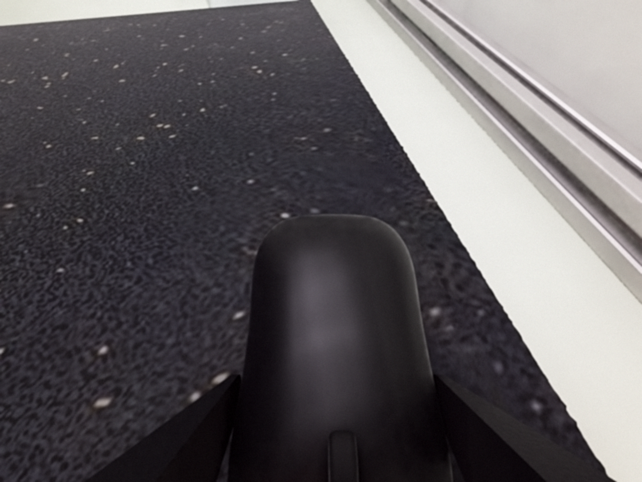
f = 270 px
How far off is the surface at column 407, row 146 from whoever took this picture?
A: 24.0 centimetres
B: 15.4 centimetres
A
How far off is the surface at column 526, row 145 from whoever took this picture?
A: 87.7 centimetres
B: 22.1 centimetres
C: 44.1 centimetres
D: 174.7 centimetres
B
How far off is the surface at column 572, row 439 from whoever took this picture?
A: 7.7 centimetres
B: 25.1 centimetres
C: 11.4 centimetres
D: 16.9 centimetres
C
